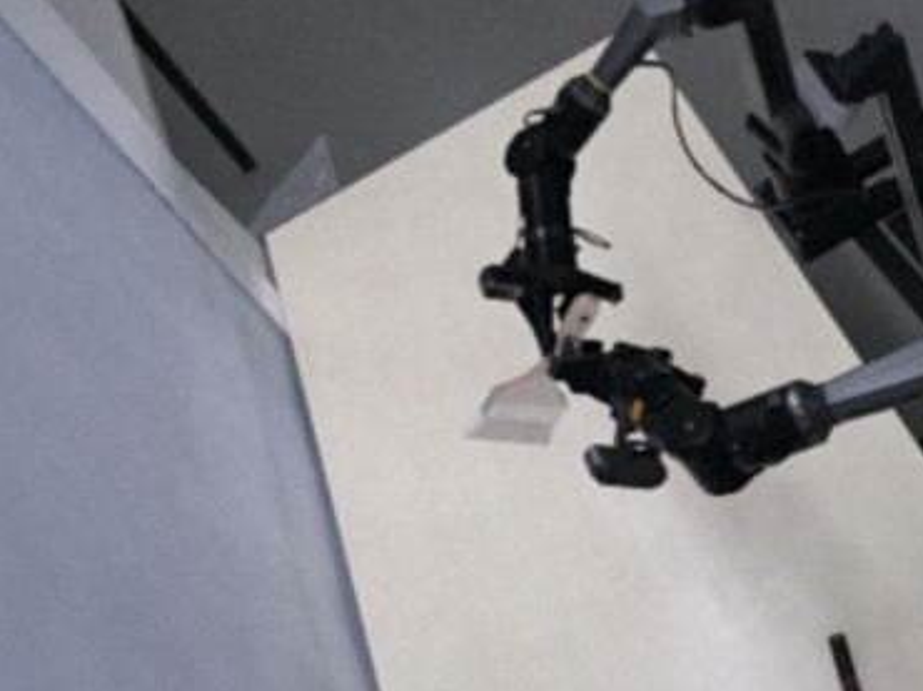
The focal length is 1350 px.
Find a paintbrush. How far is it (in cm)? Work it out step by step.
Pixel: (535, 420)
Edges: (481, 438), (560, 391)
Span in pixels = √((560 - 481)² + (438 - 391)²) = 92 px
Physical span ≈ 10.5 cm
Depth = focal length × physical span / span in pixels = 1350 × 10.5 / 92 = 154.1 cm
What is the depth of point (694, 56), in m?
3.128
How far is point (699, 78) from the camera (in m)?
3.077
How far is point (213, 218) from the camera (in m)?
2.042
